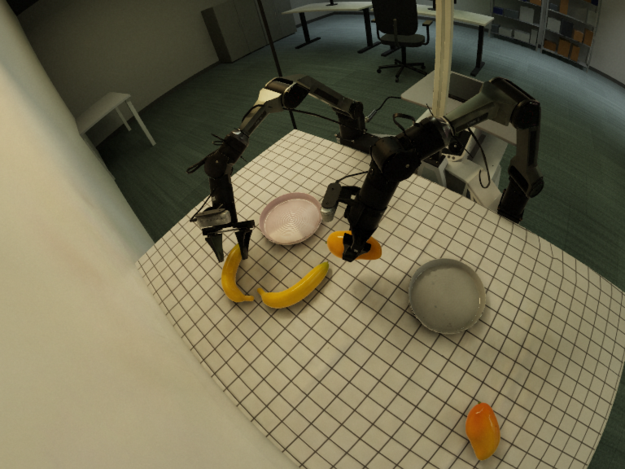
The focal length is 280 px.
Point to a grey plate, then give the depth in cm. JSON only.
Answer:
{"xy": [451, 301], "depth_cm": 56.4}

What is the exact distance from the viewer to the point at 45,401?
0.388 ft

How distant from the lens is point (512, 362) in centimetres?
44.8

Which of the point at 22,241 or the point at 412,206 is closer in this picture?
the point at 22,241

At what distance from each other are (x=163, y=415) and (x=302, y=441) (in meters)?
0.314

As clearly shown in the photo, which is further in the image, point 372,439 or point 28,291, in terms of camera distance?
point 372,439

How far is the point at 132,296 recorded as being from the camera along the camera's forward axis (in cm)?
55.0

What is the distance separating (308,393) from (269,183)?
2.139ft

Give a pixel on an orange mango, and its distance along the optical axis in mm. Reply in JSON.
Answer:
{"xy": [478, 429], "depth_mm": 355}

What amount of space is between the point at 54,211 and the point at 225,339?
502mm

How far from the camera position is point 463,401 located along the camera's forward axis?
436mm

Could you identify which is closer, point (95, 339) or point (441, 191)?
point (95, 339)

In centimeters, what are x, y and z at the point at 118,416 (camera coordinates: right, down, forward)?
(-19.6, 18.4, 19.1)

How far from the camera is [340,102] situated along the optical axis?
79.2 cm

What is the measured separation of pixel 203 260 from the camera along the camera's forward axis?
77.4 centimetres

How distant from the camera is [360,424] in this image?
457mm

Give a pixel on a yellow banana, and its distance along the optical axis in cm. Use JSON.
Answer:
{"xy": [234, 262], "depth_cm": 70.8}

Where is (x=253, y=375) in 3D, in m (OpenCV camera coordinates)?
(-0.131, 0.313, 0.555)

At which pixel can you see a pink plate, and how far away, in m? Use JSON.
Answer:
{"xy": [285, 221], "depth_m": 0.797}

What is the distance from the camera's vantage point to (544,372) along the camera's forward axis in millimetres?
410

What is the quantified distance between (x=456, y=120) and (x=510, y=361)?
0.501 metres
